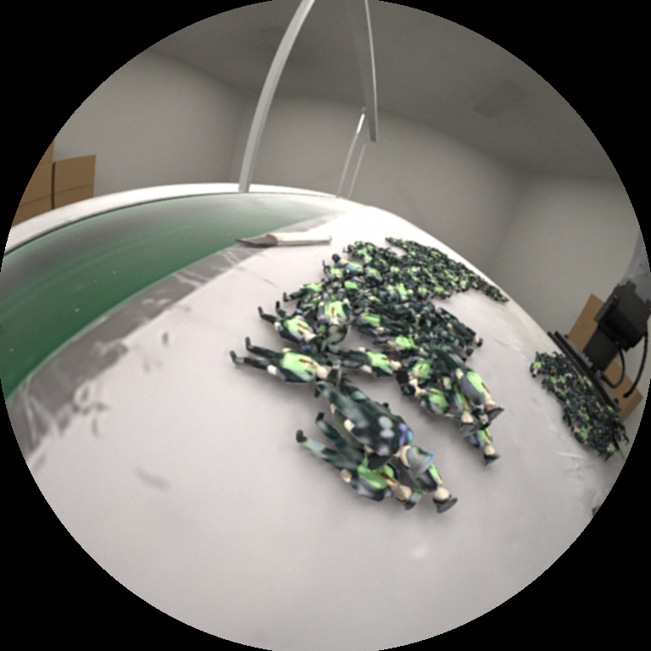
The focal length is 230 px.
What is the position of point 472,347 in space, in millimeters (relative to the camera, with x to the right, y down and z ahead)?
(85, 13, 112)

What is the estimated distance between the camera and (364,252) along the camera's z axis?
0.682 feet

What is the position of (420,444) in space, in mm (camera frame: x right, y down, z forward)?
(31, 39, 62)

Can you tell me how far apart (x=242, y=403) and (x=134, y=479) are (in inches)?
1.52

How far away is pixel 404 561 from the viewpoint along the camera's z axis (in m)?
0.03

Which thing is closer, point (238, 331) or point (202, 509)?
point (202, 509)

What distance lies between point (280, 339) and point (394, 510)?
0.07 metres

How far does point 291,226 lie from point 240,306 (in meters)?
0.21

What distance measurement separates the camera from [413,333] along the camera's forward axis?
97 millimetres

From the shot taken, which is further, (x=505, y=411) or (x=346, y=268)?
(x=346, y=268)

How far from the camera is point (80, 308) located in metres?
0.07

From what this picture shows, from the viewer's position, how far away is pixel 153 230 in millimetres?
179

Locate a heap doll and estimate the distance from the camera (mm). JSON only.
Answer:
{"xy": [355, 472], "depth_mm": 46}

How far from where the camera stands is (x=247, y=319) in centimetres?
9.3

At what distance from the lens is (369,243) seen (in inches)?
9.14

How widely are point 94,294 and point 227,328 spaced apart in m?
0.09

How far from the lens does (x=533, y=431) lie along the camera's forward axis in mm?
73

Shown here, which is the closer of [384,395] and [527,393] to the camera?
[384,395]
